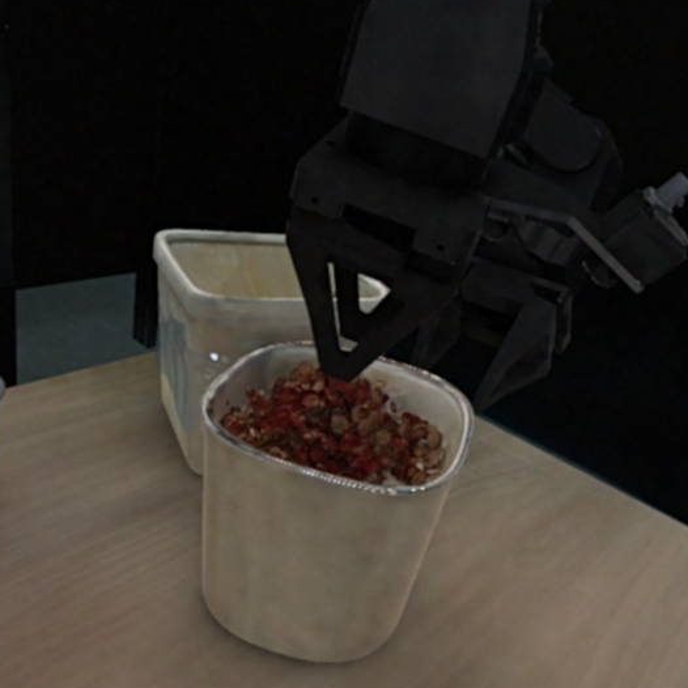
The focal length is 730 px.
The small cream bin at (272,525) lies at a distance from the cream square bin at (221,330) of about 0.159 meters.
The small cream bin at (272,525) sits 0.373 meters from the camera.
Between point (1,318) and the cream square bin at (221,330), the more distant from the lens is point (1,318).
Of the two, point (535,68) and point (226,538), the farther is point (226,538).
Point (500,382) is more remote from the camera than point (233,518) by 0.142 meters.
The distance between the lens and point (483,63) is 0.218 meters.
As the crow flies, point (233,518) to point (535,68) is 0.263 meters.
